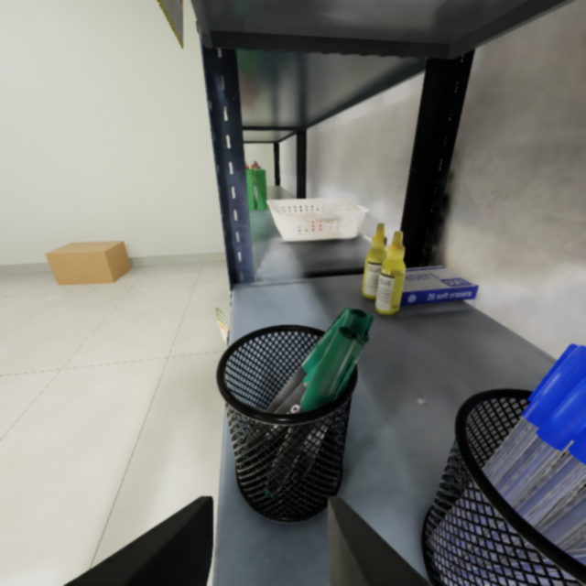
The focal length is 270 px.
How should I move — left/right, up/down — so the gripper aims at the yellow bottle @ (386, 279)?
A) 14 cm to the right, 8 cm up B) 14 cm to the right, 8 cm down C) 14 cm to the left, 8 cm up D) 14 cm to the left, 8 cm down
A

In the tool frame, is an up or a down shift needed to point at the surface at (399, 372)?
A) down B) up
A

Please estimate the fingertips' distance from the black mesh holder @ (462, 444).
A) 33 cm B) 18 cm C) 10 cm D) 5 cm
C

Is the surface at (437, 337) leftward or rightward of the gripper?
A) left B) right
B

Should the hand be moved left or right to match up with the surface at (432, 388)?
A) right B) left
A

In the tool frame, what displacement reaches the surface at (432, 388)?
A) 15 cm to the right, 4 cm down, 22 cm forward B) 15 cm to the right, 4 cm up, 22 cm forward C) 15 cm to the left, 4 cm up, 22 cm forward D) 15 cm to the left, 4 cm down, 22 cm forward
A

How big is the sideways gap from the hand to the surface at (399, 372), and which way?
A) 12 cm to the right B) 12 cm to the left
A

